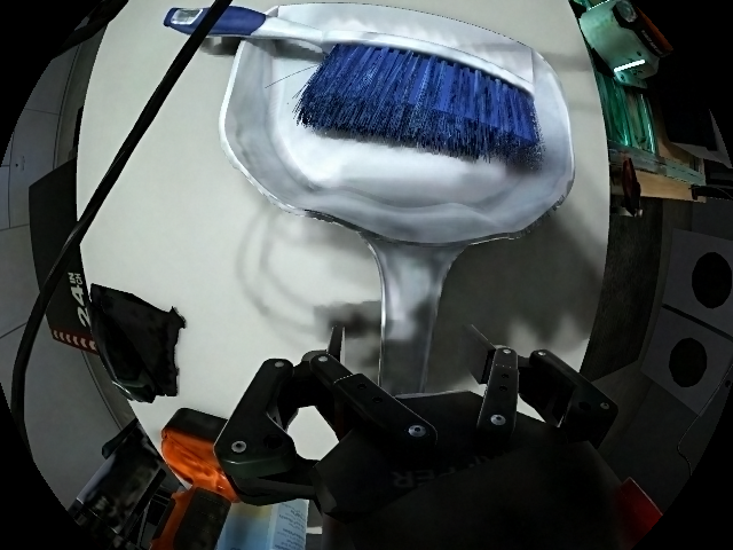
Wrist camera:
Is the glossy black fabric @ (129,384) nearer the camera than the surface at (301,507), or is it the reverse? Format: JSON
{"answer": "glossy black fabric @ (129,384)"}
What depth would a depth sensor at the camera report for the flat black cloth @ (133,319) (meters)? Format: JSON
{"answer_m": 0.191}
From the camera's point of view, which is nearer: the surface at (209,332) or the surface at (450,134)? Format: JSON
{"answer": "surface at (450,134)"}
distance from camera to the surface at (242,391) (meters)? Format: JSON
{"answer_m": 0.220}
